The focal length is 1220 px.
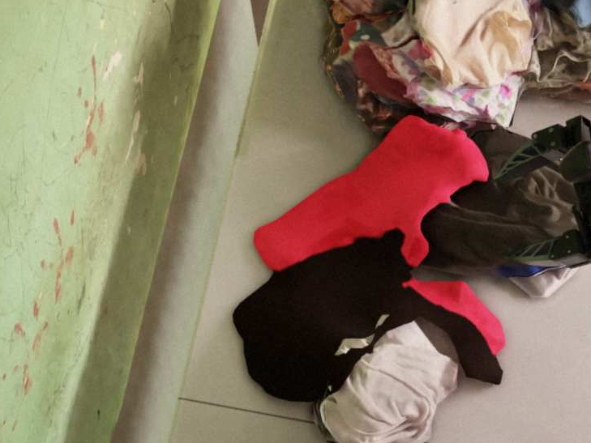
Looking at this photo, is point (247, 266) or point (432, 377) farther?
point (247, 266)

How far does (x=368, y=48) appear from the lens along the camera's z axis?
4.617 ft

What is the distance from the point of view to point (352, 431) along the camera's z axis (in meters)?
1.296

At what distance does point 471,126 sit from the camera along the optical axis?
56.53 inches

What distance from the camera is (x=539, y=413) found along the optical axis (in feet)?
4.443

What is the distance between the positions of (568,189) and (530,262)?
206mm

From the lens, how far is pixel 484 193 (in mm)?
1370

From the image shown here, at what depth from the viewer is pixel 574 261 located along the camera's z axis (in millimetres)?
1188

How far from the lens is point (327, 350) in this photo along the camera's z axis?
51.22 inches

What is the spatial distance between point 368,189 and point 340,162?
65 mm

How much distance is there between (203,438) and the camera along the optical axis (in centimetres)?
136.4

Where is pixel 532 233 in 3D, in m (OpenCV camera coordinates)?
(0.262, 0.013, 1.351)

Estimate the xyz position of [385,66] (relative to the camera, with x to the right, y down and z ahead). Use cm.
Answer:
(10.2, -17.6, 139.1)

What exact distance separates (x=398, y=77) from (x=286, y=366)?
1.143 ft

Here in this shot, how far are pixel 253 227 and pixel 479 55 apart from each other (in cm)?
33.3
